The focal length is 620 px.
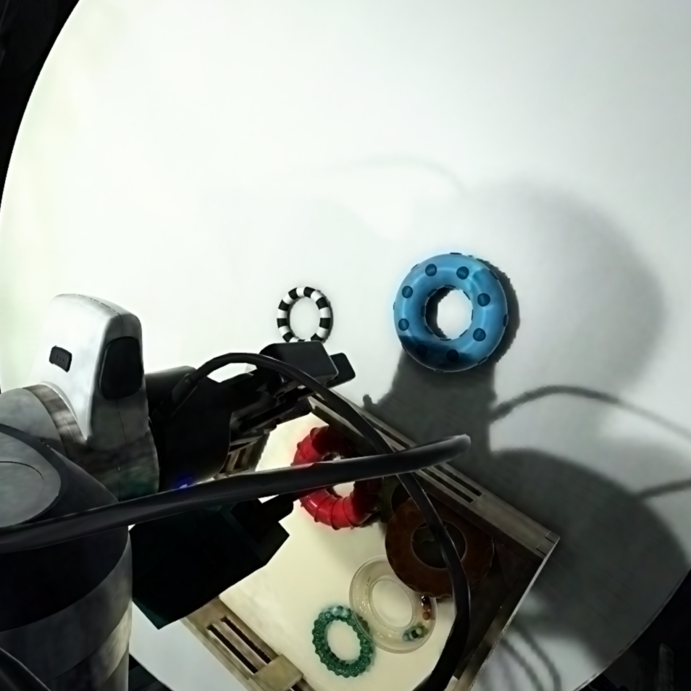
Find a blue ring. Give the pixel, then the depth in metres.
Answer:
[484,298], 0.483 metres

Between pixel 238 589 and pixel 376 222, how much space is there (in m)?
0.408

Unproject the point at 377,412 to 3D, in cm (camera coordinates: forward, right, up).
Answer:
(56.8, 2.9, -6.2)

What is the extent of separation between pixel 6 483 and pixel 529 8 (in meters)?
0.491

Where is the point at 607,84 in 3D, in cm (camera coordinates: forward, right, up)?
(46.0, 19.5, 19.4)

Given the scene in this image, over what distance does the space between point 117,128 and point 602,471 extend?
64.5cm

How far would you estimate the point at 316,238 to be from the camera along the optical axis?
1.959 feet

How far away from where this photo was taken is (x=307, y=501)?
575 millimetres

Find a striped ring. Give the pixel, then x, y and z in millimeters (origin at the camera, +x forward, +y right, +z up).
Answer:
(313, 296), at (589, -30, 47)

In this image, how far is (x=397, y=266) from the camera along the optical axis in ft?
1.816

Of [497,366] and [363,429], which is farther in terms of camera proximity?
[497,366]

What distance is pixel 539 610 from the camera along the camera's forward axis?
0.497 meters

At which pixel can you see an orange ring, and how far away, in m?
[403, 551], 0.507 m

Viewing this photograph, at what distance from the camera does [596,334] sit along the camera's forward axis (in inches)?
18.45

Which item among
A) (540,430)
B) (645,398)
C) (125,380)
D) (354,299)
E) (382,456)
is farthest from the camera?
(354,299)

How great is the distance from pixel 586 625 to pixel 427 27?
50.6cm

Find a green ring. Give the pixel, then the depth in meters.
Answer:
(336,667), 0.583 meters

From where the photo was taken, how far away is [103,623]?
0.221 metres

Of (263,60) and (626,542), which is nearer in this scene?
(626,542)

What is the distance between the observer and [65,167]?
792 mm

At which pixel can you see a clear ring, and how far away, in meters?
(396, 636), 0.539 meters

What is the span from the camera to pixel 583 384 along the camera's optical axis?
1.557 feet
